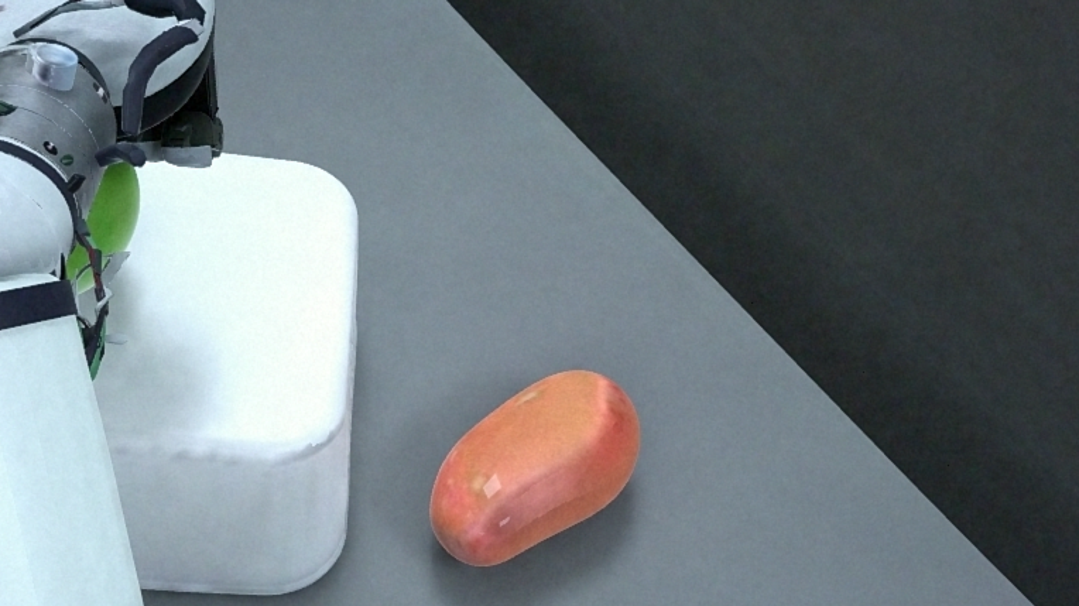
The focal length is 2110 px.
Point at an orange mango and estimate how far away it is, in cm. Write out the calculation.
Location: (519, 476)
Edges: (494, 410), (571, 526)
Apparent span = √((571 - 494)² + (526 - 410)²) = 139 px
Actual span ≈ 6.6 cm
Distance = focal length × actual span / apparent span = 2110 × 6.6 / 139 = 100.2 cm
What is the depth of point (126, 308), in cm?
94.3
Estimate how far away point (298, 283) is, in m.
0.967
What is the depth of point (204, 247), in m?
0.972
